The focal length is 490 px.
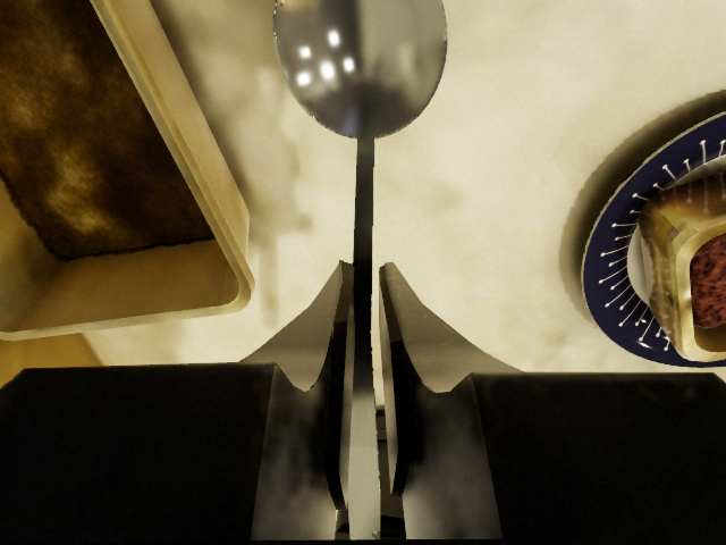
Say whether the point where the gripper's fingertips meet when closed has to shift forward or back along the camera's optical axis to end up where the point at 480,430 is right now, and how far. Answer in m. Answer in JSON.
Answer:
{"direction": "back", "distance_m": 0.110}

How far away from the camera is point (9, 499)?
0.103 feet

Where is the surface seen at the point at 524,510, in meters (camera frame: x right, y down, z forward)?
(0.010, 0.015, 0.031)

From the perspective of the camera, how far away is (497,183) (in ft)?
0.807

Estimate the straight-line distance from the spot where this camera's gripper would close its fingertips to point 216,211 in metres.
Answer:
0.091

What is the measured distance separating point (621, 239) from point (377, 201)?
0.407ft

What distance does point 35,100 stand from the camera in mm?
239

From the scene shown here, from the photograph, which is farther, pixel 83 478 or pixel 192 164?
pixel 192 164

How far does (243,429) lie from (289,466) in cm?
1.4

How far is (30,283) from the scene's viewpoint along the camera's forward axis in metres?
0.272

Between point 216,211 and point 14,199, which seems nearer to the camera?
point 216,211

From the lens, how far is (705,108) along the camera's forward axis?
21.9cm

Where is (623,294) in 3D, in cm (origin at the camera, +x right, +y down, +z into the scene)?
(14.0, 1.2, 26.2)

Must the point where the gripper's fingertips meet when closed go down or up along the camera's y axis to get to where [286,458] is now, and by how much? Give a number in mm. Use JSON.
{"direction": "down", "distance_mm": 20}

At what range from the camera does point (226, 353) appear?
327 mm

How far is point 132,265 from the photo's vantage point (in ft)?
0.887

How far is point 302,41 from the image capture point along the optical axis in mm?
131

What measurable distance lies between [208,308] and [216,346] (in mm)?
100

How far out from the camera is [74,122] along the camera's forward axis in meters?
0.244

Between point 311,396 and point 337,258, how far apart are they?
21.8 centimetres

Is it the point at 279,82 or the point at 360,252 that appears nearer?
the point at 360,252

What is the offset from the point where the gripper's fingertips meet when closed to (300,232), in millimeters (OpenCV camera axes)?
(-35, -19, 125)

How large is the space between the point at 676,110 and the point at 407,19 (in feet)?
0.530

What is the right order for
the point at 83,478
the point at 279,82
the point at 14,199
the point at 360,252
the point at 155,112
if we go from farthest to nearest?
1. the point at 14,199
2. the point at 279,82
3. the point at 155,112
4. the point at 360,252
5. the point at 83,478

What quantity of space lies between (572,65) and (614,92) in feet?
0.078

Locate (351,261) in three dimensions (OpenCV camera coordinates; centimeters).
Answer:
(-0.7, -0.6, 27.9)

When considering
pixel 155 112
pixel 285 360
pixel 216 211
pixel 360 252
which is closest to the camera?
pixel 285 360
